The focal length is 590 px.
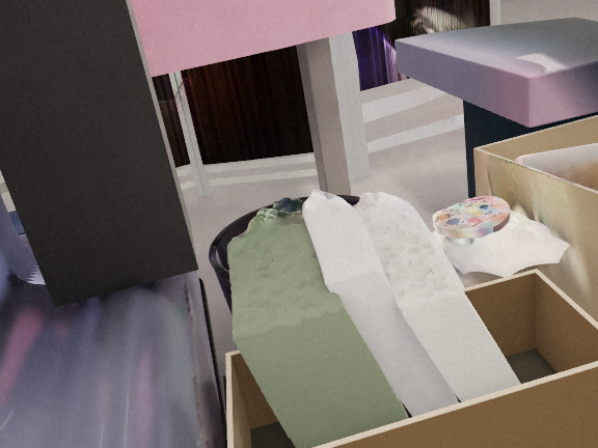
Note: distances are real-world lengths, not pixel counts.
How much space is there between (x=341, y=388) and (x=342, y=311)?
7.0 centimetres

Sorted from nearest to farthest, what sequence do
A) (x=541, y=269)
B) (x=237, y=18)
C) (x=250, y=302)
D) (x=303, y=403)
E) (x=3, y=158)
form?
1. (x=3, y=158)
2. (x=303, y=403)
3. (x=250, y=302)
4. (x=237, y=18)
5. (x=541, y=269)

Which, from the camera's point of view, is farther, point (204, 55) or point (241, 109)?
point (241, 109)

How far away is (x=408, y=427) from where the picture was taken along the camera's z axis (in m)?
0.48

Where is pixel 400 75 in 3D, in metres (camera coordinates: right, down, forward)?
(0.292, -0.431, 1.732)

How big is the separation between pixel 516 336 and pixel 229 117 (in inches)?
49.66

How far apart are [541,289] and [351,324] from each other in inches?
9.29

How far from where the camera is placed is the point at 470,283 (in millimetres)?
768

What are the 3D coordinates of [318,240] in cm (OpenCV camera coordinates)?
(2.0, 1.7, 63.6)

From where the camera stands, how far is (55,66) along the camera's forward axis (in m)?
0.47

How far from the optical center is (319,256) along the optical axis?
1.987 feet

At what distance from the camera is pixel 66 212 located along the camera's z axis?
1.693ft

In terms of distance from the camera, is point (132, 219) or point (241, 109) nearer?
point (132, 219)

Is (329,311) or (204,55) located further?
(204,55)

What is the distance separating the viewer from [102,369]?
44.4 cm

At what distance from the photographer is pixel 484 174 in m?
0.93

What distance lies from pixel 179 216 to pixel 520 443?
0.36m

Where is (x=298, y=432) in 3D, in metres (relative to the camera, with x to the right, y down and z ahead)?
(-0.001, 0.188, 0.531)

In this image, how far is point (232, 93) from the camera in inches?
68.16

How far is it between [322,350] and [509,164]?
18.78 inches

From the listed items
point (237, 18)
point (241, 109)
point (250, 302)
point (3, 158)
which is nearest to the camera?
point (3, 158)

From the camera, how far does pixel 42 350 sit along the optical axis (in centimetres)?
52.1

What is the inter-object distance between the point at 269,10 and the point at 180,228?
373 millimetres
